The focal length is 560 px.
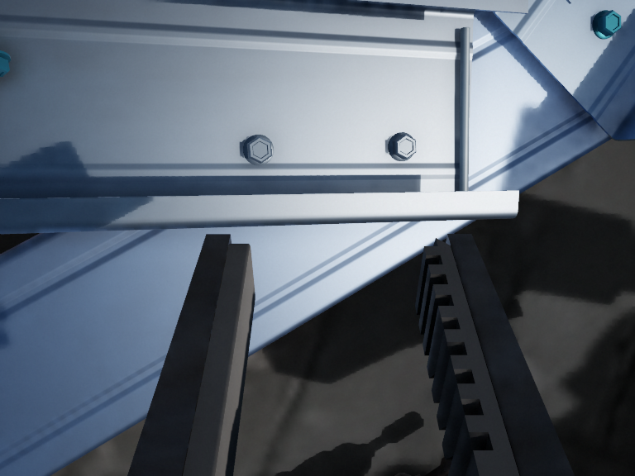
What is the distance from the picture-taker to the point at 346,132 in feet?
0.648

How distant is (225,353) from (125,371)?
143 millimetres

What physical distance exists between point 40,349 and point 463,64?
0.177m

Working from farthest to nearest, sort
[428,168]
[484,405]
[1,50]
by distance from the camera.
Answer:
[428,168]
[1,50]
[484,405]

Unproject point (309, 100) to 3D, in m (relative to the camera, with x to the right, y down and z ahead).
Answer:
(-0.003, -0.048, 0.192)

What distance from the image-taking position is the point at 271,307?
20.3 cm

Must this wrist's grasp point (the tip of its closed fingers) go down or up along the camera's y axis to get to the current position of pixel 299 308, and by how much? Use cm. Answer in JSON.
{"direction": "down", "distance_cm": 2.1}

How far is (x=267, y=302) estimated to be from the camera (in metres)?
0.202

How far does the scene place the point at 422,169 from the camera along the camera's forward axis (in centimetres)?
20.6

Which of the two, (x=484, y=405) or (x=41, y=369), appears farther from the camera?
(x=41, y=369)

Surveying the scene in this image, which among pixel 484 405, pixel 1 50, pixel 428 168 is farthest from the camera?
pixel 428 168

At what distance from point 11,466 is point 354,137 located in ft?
0.534

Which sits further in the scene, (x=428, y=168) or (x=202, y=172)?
(x=428, y=168)

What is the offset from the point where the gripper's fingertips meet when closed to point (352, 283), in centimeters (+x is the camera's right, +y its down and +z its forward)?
(1.0, 1.2, 12.4)

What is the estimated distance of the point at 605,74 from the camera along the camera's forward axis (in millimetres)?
215

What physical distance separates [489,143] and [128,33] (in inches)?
5.31

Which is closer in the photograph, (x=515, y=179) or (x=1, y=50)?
(x=1, y=50)

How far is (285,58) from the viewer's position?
18.8 cm

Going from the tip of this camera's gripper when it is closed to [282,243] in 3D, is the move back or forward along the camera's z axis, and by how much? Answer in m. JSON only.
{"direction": "forward", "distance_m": 0.115}

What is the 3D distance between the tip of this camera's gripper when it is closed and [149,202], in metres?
0.084

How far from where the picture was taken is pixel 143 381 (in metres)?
0.195

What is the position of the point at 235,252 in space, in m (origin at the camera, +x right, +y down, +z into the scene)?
(-0.012, 0.002, 0.079)

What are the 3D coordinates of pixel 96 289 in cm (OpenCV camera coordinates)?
(-7.4, 1.7, 18.6)

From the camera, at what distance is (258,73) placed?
7.35 inches

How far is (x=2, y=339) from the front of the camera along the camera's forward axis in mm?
181

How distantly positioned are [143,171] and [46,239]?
0.038m

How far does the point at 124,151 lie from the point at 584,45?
0.566 ft
